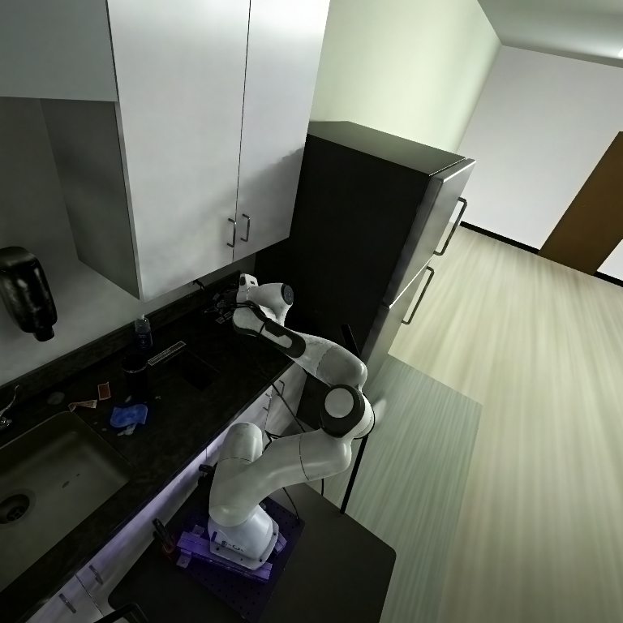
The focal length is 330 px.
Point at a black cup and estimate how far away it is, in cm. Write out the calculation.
Position in the image: (135, 363)
Endpoints: (133, 353), (138, 397)
Apparent size = sqrt((138 - 133)^2 + (397 - 353)^2) = 44 px
Real size: about 17.4 cm
Depth = focal length * real size / apparent size = 330 * 17.4 / 44 = 130.5 cm
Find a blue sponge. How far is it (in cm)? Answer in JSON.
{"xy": [134, 413], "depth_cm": 121.1}
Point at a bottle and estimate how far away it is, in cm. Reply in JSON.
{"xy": [143, 344], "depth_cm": 145.3}
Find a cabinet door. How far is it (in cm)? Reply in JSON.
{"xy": [188, 187], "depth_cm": 97.2}
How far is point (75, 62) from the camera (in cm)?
62.1
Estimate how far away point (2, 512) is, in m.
1.068
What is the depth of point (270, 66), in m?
1.024
